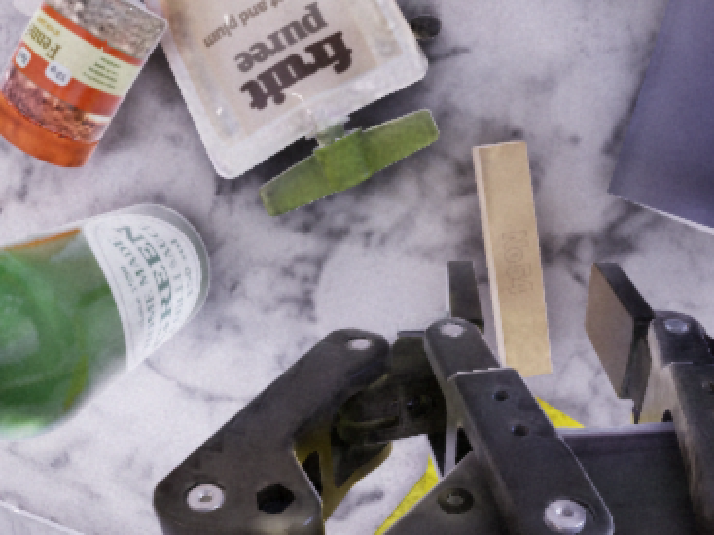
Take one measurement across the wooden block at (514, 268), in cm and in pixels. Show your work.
Physical span ≈ 7.5 cm
Endpoints: (498, 144), (529, 377)
Span in the image = √((529 - 498)² + (377 - 144)²) = 235 px
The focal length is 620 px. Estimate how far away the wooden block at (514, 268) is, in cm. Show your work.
Distance from the camera = focal length · physical span / span in the image = 620 · 7.5 / 235 = 19.8 cm
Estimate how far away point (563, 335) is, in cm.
22.2
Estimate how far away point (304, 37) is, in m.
0.186
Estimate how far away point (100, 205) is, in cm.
21.3
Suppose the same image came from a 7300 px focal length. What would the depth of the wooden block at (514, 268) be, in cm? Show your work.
Distance from the camera = focal length · physical span / span in the image = 7300 · 7.5 / 235 = 233.0 cm
